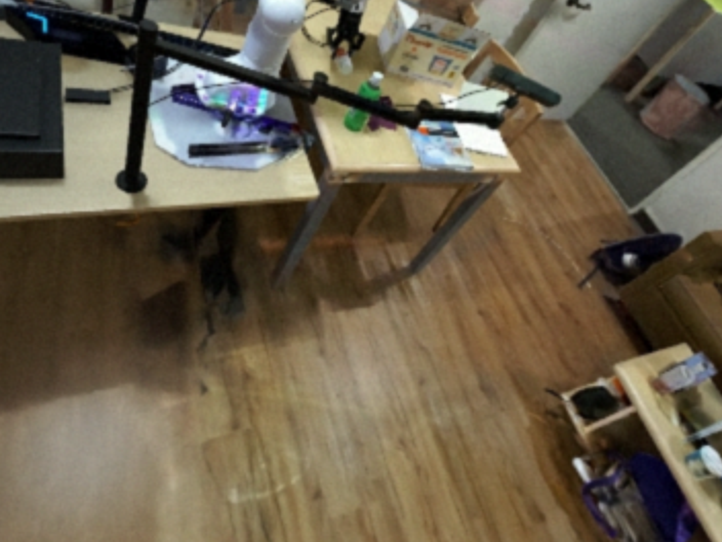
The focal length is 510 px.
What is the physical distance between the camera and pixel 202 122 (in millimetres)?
1360

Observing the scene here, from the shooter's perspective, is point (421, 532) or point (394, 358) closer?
point (421, 532)

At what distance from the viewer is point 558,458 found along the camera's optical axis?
2.151 metres

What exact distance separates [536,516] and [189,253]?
1618 millimetres

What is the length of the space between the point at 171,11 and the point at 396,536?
2.331 metres

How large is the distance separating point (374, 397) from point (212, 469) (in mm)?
598

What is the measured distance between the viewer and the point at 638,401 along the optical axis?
73.80 inches

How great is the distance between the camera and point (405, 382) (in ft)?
6.767

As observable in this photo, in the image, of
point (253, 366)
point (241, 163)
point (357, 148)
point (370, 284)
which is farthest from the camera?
point (370, 284)

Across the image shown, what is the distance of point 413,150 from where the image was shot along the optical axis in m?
1.602

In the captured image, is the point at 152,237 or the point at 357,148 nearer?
the point at 357,148

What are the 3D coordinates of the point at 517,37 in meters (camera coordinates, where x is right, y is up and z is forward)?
(1.021, 1.516, 3.016)

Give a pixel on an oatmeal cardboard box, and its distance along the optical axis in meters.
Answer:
(439, 44), 1.705 meters

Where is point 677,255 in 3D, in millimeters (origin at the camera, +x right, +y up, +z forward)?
(1598, 89, 2454)

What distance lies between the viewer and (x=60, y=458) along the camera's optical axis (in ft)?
5.088

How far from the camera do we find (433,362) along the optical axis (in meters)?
2.160

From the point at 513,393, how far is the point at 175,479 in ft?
4.389

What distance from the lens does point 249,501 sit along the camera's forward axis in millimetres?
1669
